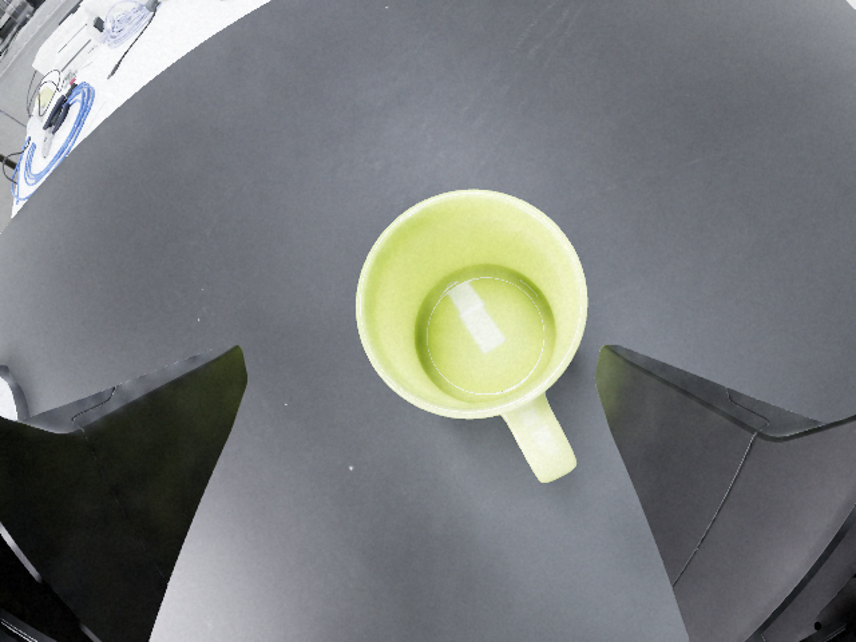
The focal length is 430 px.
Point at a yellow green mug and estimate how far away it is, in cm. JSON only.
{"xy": [463, 269], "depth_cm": 23.8}
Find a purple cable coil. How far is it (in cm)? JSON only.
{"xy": [126, 32], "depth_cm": 48.0}
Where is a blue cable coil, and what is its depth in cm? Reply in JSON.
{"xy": [46, 170], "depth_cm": 44.7}
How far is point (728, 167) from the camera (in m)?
0.229
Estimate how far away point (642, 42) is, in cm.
25.9
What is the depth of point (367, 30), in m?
0.315
